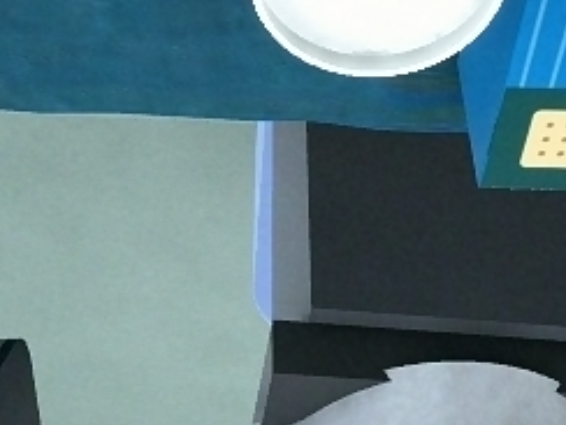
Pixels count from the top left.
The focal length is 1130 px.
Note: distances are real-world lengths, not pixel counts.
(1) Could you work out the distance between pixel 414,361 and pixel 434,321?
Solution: About 2 centimeters
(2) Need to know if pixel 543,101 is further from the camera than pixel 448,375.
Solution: No
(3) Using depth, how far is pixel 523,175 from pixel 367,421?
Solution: About 17 centimeters
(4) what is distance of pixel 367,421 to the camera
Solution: About 46 centimeters
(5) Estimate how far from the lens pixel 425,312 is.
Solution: About 48 centimeters
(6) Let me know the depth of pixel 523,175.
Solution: About 33 centimeters
